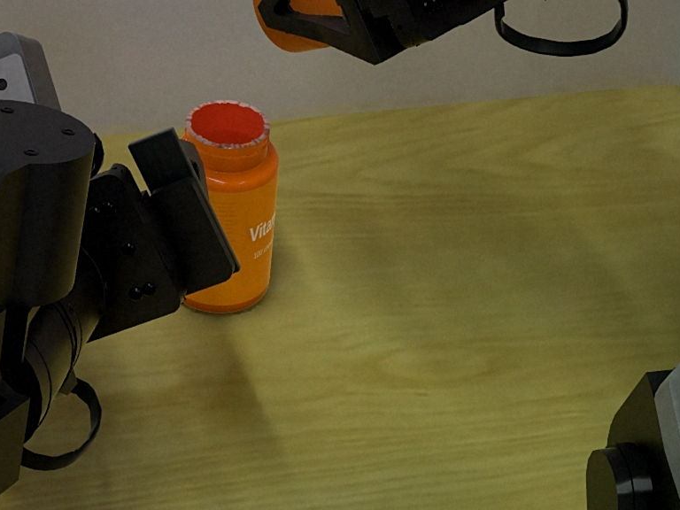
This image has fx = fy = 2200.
Operator: So how far away from us is the point at (29, 498) in this picture?
Robot: 0.97 meters.
Operator: How much distance separates the camera from the point at (432, 419)?
Robot: 1.03 meters.
Operator: Now determine: the point at (544, 465) or the point at (573, 127), which is farther from the camera?
Robot: The point at (573, 127).
Operator: How far is the point at (284, 390) from the point at (432, 419)?
Robot: 0.07 meters.
Operator: From the camera's point of view, which is nearer: the point at (284, 390) or the point at (649, 115)?
Robot: The point at (284, 390).
Operator: From where this photo was taken, how far away is the point at (506, 319)?
Robot: 1.10 meters.
Operator: The point at (506, 319) and the point at (544, 465): distance?
Robot: 0.11 meters.
